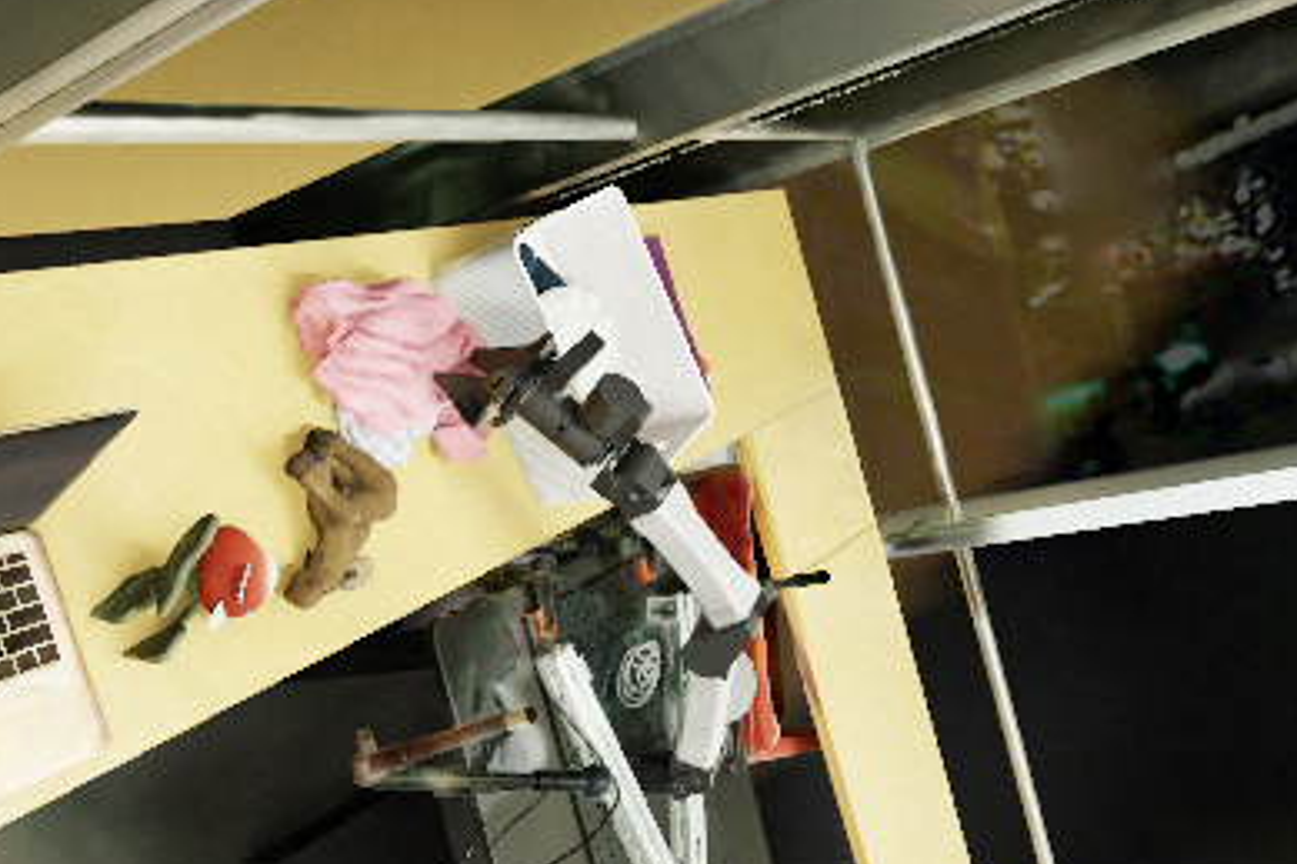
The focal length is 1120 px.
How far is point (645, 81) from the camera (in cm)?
164.8
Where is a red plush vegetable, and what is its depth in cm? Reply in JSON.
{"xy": [228, 592], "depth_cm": 109.9}
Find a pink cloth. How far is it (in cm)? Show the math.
Location: (385, 368)
Endpoints: (388, 281), (388, 433)
Apparent span = 433 − 281 = 152 px
True span ≈ 18.0 cm
Depth = focal length × true span / apparent span = 1120 × 18.0 / 152 = 132.6 cm
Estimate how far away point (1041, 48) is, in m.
2.31
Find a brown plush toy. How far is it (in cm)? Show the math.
Location: (341, 545)
Endpoints: (341, 437), (341, 589)
Apparent span = 589 − 437 = 152 px
True span ≈ 17.2 cm
Depth = focal length × true span / apparent span = 1120 × 17.2 / 152 = 126.7 cm
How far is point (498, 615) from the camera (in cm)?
147.7
